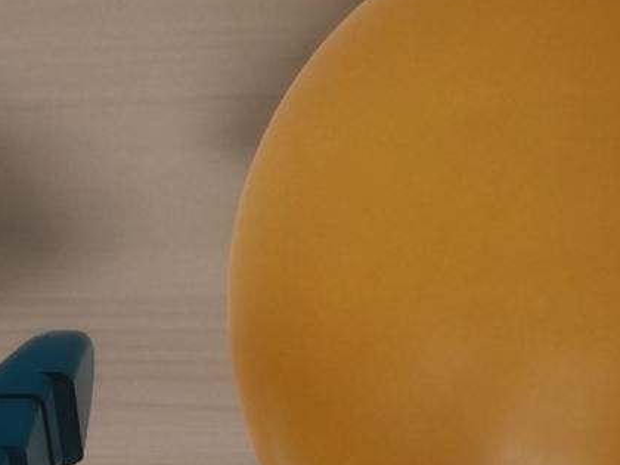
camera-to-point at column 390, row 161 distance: 8 cm
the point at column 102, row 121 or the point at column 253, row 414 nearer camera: the point at column 253, row 414
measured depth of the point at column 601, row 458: 7 cm
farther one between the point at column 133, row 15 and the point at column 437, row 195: the point at column 133, row 15
